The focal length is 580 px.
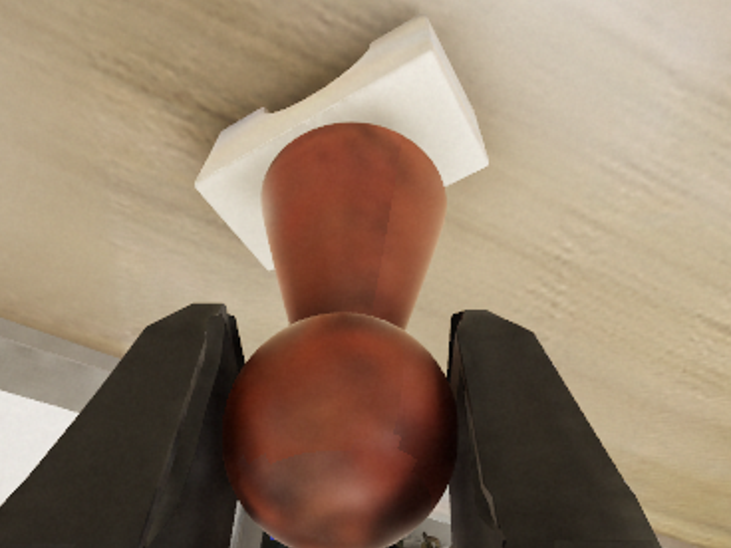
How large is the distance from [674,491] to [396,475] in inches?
9.83

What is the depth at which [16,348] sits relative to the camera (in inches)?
8.34

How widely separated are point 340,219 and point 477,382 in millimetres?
39

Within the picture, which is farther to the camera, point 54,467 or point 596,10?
point 596,10

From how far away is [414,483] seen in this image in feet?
0.219

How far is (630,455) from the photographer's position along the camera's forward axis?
0.244 metres

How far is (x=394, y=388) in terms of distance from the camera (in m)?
0.067

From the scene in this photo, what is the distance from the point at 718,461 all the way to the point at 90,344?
0.258 metres

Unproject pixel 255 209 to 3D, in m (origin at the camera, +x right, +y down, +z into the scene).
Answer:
(-0.026, -0.015, 0.138)

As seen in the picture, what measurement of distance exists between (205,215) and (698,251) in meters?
0.152

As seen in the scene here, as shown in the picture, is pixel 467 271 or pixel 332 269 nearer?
pixel 332 269

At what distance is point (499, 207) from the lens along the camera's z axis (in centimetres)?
17.0

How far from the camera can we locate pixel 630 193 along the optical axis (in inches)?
6.54

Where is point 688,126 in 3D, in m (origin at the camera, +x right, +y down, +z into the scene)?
(0.086, -0.040, 0.153)

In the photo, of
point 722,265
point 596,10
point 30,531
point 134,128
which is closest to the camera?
point 30,531

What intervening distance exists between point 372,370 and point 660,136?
0.418ft

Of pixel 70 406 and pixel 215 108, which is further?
pixel 70 406

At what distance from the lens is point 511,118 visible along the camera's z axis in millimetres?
153

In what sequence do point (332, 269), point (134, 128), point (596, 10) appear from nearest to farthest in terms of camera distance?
point (332, 269) < point (596, 10) < point (134, 128)

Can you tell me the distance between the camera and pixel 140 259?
0.186 m

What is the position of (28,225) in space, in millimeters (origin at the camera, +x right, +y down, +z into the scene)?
(-101, -15, 179)

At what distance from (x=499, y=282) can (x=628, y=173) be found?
0.051 metres

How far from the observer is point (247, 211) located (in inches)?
5.45
